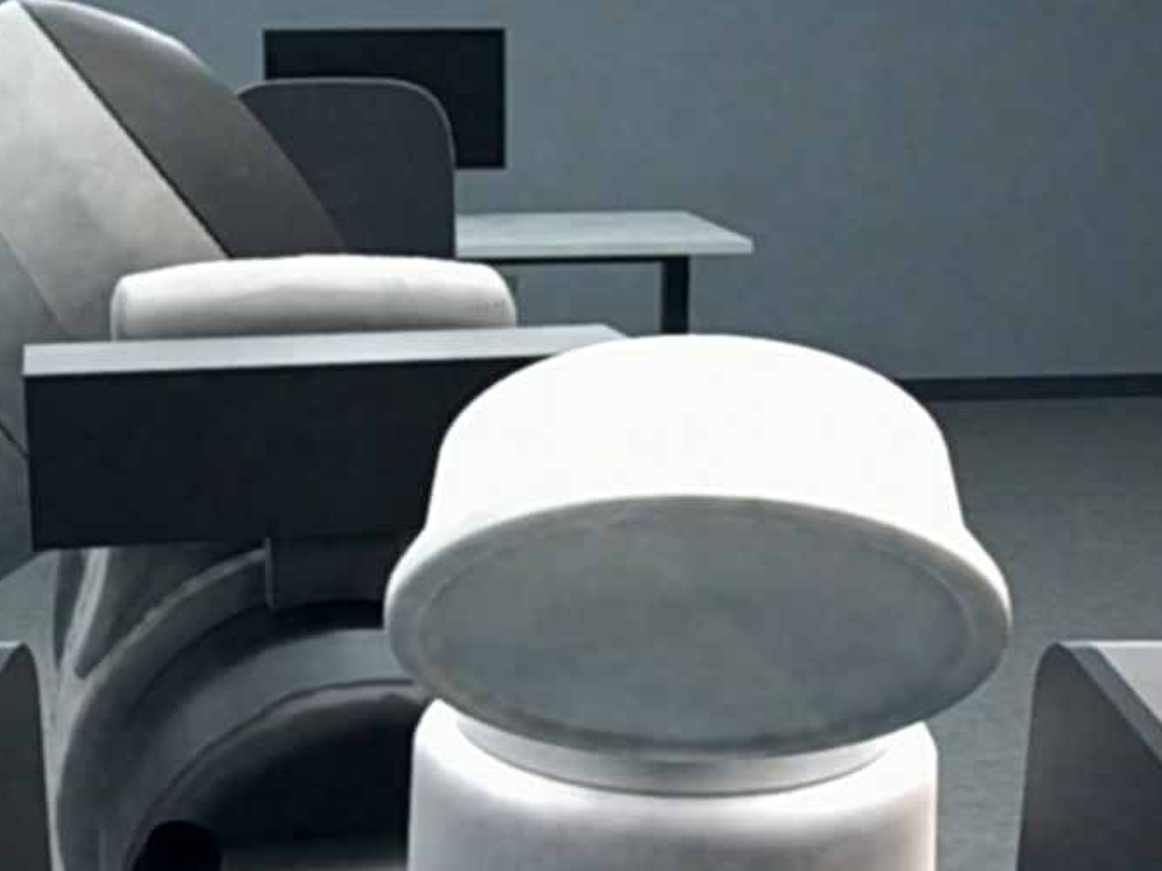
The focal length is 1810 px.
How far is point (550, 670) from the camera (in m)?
0.097
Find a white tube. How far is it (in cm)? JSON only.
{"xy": [770, 547], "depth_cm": 8.3}
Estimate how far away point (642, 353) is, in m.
0.086
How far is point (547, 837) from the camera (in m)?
0.110
